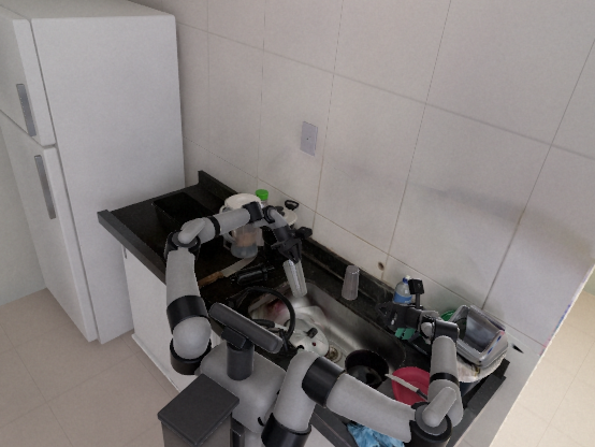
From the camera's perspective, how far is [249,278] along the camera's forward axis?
1.676 m

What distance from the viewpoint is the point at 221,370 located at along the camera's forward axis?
1002mm

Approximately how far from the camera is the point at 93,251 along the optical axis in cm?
223.5

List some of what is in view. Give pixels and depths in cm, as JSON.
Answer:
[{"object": "drinking glass", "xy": [295, 273], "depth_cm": 144.9}]

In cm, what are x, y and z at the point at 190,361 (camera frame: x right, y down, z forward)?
(-24.6, 31.8, 102.8)

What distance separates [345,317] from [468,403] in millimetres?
535

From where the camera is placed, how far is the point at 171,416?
88.4 cm

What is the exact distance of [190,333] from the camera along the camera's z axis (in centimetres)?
96.5

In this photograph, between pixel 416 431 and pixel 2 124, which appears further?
pixel 2 124

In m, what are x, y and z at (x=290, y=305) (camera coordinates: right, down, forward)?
(-0.025, 0.298, 1.608)

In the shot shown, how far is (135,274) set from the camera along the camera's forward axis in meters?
2.158

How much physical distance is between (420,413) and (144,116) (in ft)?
5.907

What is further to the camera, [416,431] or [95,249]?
[95,249]

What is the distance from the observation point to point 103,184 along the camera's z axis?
6.924ft

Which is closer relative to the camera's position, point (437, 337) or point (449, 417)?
point (449, 417)

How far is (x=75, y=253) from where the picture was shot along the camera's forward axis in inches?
85.39

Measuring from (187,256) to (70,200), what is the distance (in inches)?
46.77

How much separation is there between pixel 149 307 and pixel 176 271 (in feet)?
3.961
